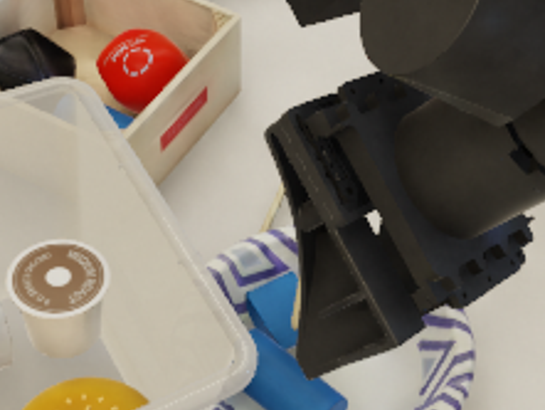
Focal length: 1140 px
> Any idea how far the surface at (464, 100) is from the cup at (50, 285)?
10.9 inches
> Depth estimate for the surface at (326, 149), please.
17.6 inches
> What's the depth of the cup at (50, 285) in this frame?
22.3 inches
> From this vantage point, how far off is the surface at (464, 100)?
14.2 inches
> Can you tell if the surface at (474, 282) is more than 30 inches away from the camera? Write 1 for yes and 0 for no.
0
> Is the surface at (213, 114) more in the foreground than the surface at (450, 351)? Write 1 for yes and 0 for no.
0
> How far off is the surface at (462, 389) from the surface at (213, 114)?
9.8 inches
